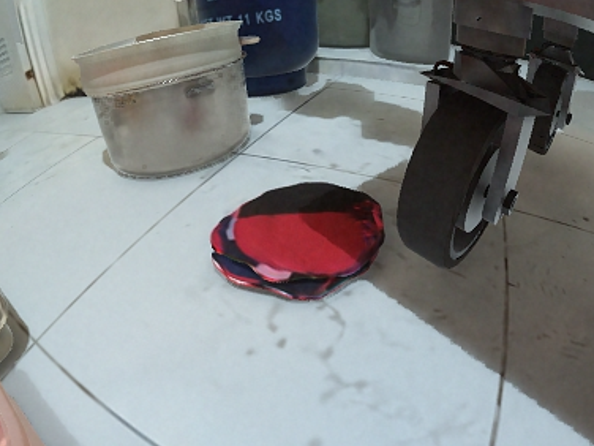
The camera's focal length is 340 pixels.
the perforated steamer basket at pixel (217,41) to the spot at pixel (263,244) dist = 29.6 centimeters
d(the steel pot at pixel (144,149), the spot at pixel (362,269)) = 34.9 centimeters
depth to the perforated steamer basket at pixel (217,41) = 41.9 centimeters
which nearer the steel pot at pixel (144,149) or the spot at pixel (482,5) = the spot at pixel (482,5)
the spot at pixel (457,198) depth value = 20.3 centimeters
